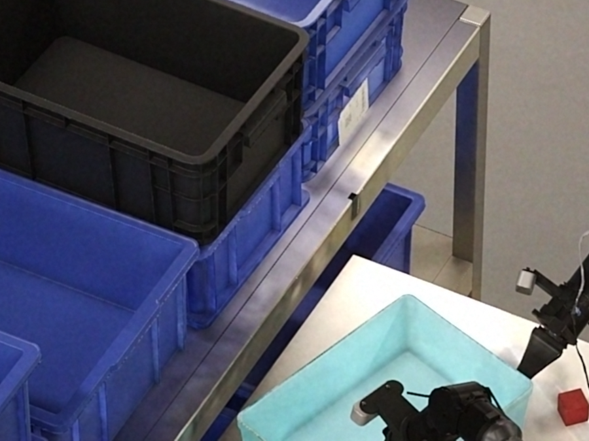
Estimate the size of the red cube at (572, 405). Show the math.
Physical span ≈ 4.6 cm
Edge pixels: (569, 390), (577, 423)
Apparent span = sqrt((577 - 569)^2 + (423 - 390)^2) = 34 px
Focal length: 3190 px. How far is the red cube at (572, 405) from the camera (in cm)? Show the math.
Distance from the camera = focal length * physical span / apparent span = 3190 * 4.6 / 34 = 431.6 cm
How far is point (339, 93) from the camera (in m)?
4.499
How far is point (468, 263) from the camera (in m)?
5.108
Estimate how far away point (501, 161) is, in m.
5.857
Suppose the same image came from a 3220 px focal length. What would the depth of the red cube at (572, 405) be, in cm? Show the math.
Distance from the camera = focal length * physical span / apparent span = 3220 * 4.6 / 34 = 435.6 cm
